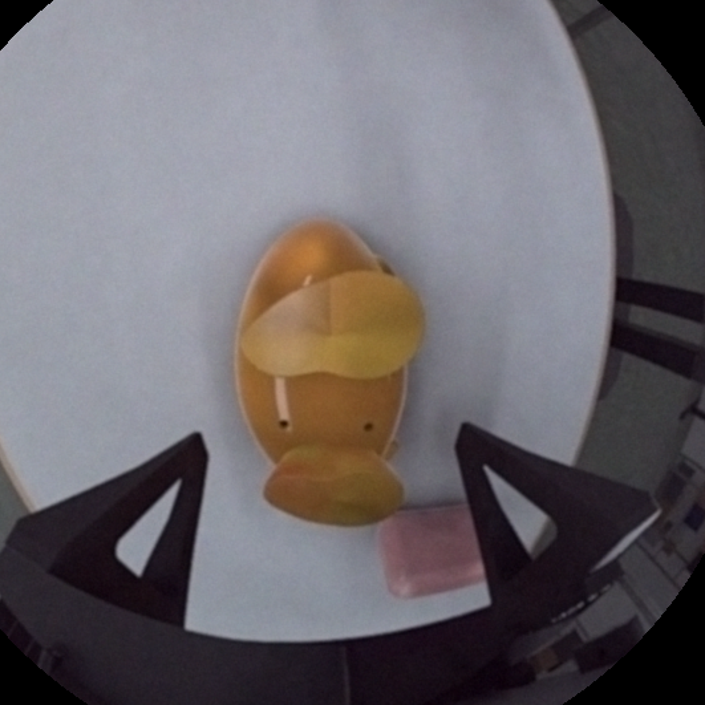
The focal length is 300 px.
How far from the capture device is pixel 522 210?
132 mm

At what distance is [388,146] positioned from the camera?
4.48 inches

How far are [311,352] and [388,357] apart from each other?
21mm

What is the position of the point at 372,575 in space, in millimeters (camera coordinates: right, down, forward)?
(21, 185, 201)

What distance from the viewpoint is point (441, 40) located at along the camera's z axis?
0.314 ft

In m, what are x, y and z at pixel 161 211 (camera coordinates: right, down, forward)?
(-0.086, -0.064, 0.106)

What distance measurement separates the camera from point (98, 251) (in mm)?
104

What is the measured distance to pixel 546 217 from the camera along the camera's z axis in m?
0.14

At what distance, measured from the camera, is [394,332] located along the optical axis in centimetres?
7.9

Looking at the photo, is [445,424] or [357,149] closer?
[357,149]

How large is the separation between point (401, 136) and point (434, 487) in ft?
0.65

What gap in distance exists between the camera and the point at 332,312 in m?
0.07

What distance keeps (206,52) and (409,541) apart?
0.29 m

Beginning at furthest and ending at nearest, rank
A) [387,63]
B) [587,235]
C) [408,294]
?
[587,235]
[387,63]
[408,294]

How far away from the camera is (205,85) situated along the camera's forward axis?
0.09m

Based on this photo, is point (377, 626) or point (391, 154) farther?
point (377, 626)

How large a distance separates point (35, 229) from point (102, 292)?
7.1cm
